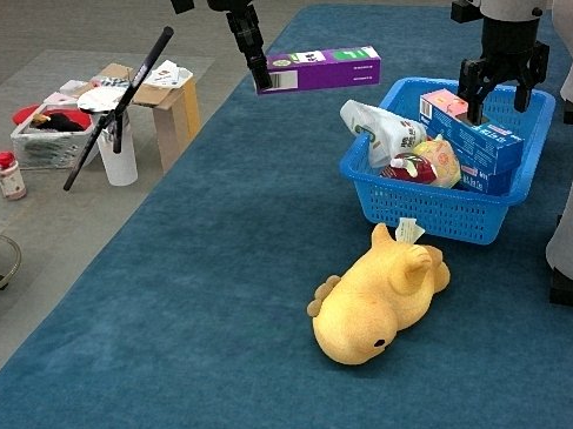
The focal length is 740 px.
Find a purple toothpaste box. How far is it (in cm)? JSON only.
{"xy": [324, 68], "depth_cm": 102.1}
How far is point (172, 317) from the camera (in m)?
1.015
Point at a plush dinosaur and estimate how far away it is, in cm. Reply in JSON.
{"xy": [366, 300], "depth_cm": 89.3}
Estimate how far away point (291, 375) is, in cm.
91.3
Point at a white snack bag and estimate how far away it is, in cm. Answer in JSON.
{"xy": [370, 120], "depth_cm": 115.5}
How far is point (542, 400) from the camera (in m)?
0.850
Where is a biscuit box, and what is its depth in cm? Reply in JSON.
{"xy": [447, 108], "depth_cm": 121.3}
